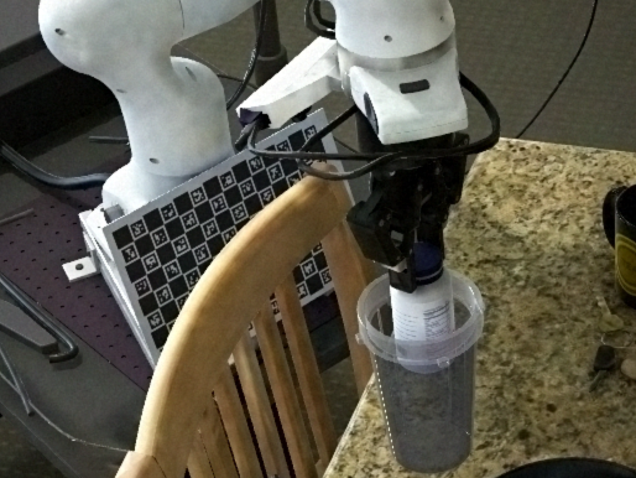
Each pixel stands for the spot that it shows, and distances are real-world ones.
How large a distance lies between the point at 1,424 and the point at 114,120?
86.7cm

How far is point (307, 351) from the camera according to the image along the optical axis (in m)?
1.826

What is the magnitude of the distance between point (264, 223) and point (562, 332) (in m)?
0.301

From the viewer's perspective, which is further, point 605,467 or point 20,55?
point 20,55

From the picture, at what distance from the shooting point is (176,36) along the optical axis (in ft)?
6.119

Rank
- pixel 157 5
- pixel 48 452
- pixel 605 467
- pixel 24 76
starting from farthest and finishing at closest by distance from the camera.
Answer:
pixel 24 76, pixel 48 452, pixel 157 5, pixel 605 467

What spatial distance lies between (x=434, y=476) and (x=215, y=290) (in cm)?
27.5

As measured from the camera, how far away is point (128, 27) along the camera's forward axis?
1820mm

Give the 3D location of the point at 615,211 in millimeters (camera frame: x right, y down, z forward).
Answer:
(273, -26, 1661)

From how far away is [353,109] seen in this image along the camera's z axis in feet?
4.390

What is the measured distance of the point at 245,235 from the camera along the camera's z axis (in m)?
1.724

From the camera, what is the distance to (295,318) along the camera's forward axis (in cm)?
179.6

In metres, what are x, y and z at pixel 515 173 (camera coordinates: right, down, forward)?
(0.205, -0.068, 1.885)

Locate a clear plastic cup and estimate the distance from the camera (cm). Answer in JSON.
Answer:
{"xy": [434, 403], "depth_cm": 149.0}

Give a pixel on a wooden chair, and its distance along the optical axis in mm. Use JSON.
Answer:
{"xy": [159, 445], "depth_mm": 1521}

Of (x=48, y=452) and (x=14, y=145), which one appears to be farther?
(x=14, y=145)

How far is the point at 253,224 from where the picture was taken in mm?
1738

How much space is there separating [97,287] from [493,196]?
54.0cm

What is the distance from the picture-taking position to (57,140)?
2.413 meters
